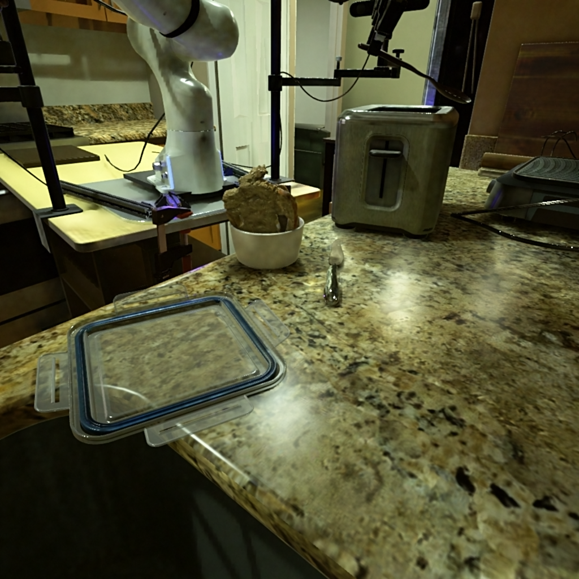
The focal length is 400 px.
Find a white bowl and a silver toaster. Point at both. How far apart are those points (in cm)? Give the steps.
White bowl: pixel (255, 245), depth ≈ 53.2 cm
Silver toaster: pixel (399, 157), depth ≈ 62.2 cm
Gap across the image ≈ 26.3 cm
Depth gap = 62.2 - 53.2 = 9.0 cm
Distance = √(gap across the image² + depth gap²) = √(26.3² + 9.0²) = 27.8 cm
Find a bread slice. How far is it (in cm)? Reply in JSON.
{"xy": [260, 207], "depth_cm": 52.8}
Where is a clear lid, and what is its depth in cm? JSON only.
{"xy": [178, 359], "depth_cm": 37.4}
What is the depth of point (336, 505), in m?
0.250
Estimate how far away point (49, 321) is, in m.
1.924
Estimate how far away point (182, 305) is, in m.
0.455
